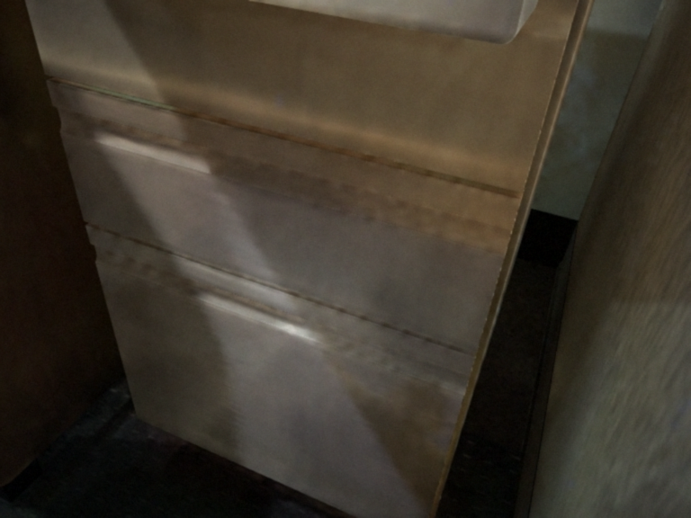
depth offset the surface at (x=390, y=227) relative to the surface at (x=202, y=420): -258 mm
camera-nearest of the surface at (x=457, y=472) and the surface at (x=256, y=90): the surface at (x=256, y=90)
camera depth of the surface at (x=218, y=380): 588 mm
